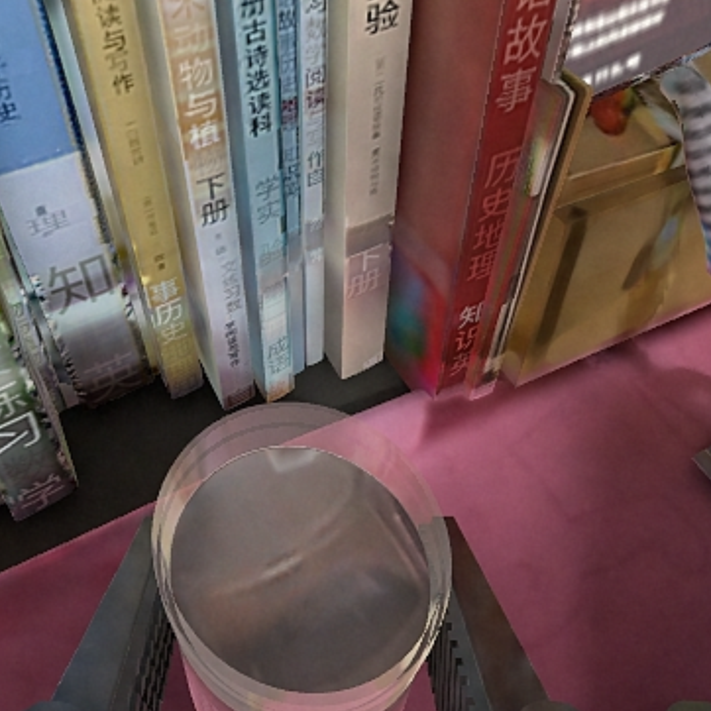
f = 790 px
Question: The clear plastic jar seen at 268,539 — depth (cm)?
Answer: 15.8 centimetres.

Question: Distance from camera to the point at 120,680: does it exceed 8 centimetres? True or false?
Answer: True.

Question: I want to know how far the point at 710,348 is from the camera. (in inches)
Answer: 11.8 inches.

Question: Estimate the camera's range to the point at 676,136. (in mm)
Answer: 234 millimetres.

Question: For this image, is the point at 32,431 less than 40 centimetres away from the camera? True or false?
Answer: True.

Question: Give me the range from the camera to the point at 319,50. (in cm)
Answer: 19.6 centimetres.

